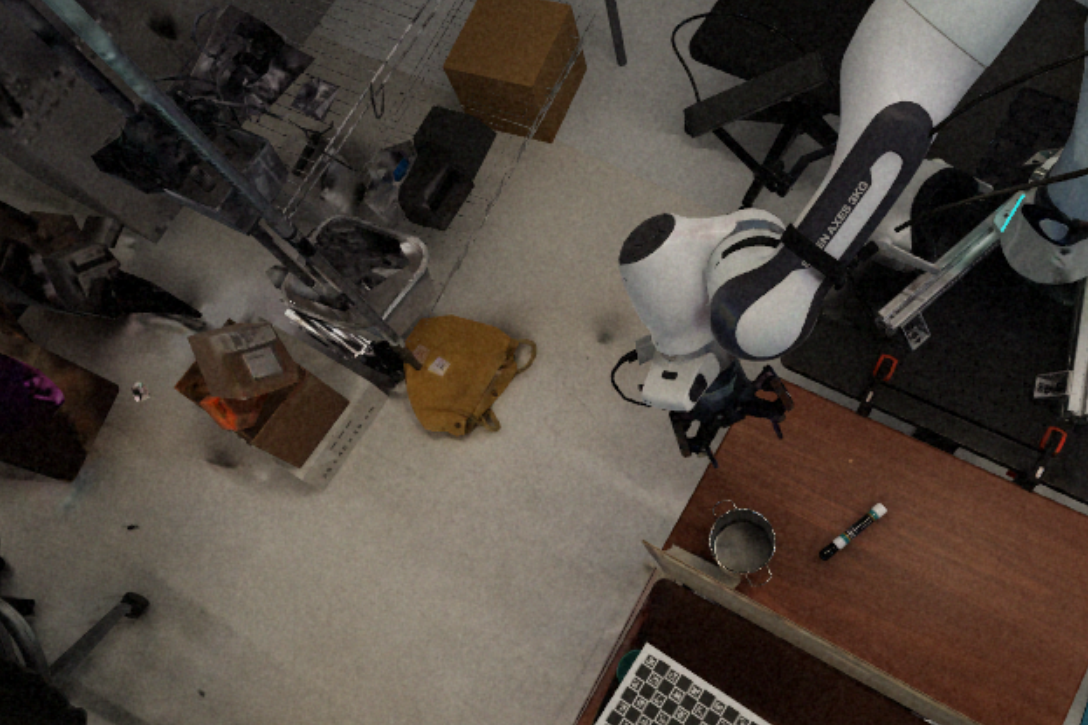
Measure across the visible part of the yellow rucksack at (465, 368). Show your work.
Real span ≈ 33.8 cm
Opposite edges: (448, 431), (478, 321)
Span in the image = √((478 - 448)² + (431 - 321)²) = 114 px
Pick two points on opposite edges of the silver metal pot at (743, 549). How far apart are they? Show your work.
Real span ≈ 10.5 cm
Opposite edges: (737, 577), (746, 508)
Span in the image = √((746 - 737)² + (577 - 508)²) = 70 px
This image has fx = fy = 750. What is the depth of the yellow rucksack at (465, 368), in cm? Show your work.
Distance = focal length × real span / span in the image = 750 × 33.8 / 114 = 222.4 cm
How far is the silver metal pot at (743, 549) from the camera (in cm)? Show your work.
Distance = focal length × real span / span in the image = 750 × 10.5 / 70 = 112.5 cm
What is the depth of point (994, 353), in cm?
117.6
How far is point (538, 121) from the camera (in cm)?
228.8
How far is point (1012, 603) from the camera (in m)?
1.066
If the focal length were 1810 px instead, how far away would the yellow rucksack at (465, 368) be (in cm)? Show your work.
Distance = focal length × real span / span in the image = 1810 × 33.8 / 114 = 536.6 cm
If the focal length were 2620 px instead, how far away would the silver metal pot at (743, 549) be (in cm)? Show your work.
Distance = focal length × real span / span in the image = 2620 × 10.5 / 70 = 393.0 cm
